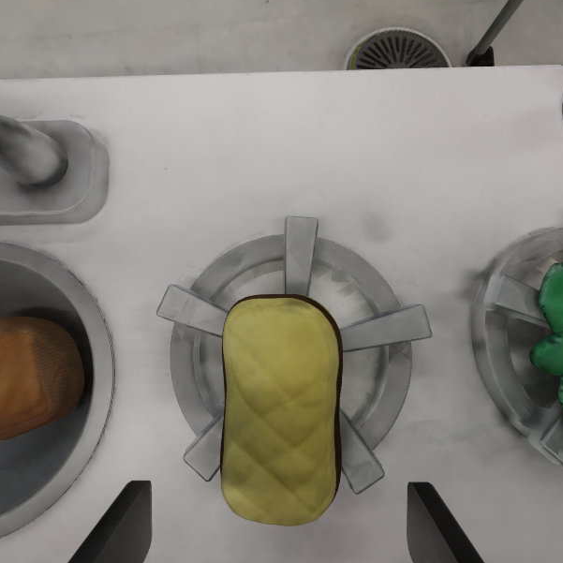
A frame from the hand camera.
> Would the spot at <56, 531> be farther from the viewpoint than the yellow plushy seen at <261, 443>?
yes
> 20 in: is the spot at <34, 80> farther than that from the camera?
no
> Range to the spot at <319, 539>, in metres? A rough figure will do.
about 0.17 m
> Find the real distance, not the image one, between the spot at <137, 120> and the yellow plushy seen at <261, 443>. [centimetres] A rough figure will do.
about 20 cm
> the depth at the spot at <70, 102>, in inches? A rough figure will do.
about 8 in
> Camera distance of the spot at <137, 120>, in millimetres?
about 202 mm
